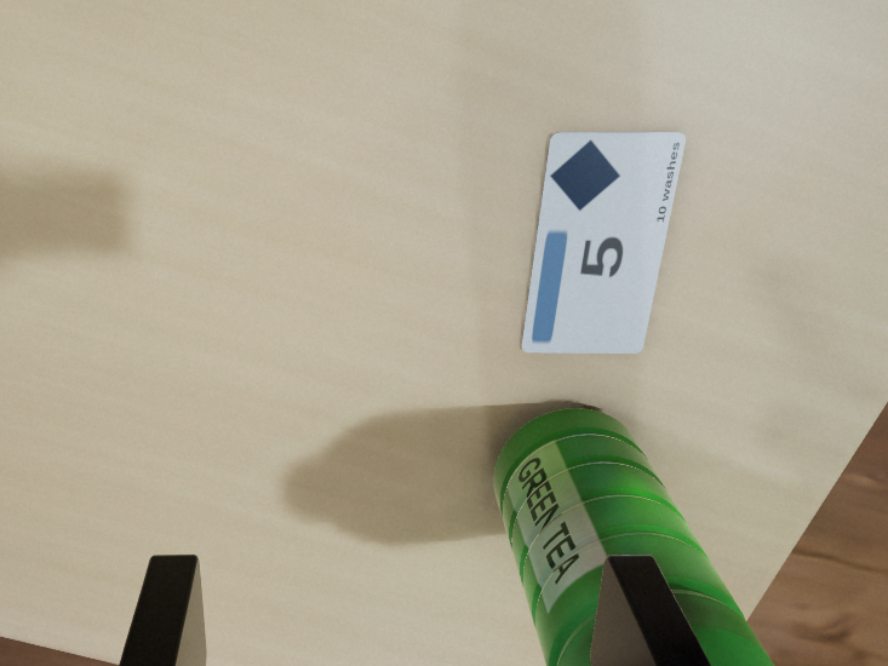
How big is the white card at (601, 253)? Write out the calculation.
Physical size ≈ 8.5 cm
Endpoints: (588, 353), (618, 132)
Apparent size = sqrt((618 - 588)^2 + (353 - 132)^2) = 223 px
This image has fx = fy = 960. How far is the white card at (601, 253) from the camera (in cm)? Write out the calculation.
Distance = focal length * physical size / apparent size = 960 * 8.5 / 223 = 36.6 cm
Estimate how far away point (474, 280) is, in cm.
37.2
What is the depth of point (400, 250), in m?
0.366
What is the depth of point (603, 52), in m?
0.333
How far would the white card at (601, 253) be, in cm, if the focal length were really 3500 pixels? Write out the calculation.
Distance = focal length * physical size / apparent size = 3500 * 8.5 / 223 = 133.4 cm
